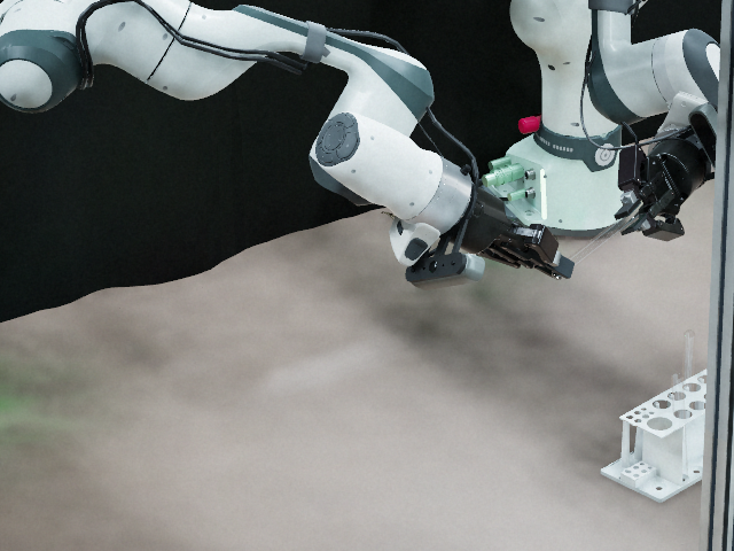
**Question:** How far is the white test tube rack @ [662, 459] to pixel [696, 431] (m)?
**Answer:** 0.07 m

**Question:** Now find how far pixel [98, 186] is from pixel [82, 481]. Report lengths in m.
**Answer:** 0.54 m

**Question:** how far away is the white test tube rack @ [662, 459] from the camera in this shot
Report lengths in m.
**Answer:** 4.15 m

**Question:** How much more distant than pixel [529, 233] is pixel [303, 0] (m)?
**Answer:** 0.68 m

